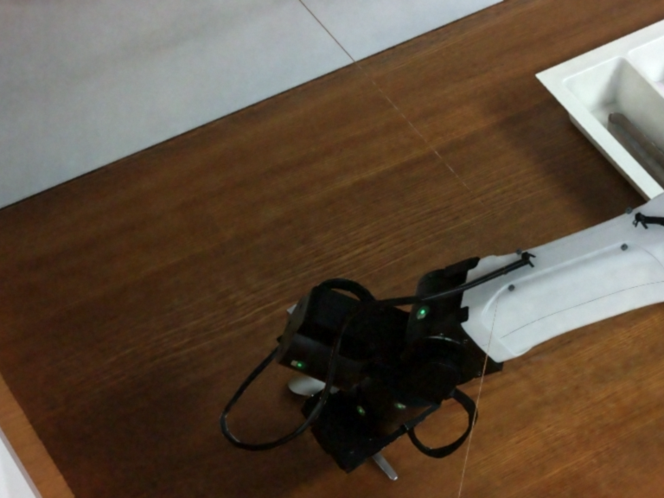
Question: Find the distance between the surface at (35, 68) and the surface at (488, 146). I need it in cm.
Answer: 45 cm

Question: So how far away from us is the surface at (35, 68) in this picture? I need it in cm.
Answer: 167 cm

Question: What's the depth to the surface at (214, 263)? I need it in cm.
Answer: 172 cm

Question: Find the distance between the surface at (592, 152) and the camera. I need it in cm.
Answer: 182 cm

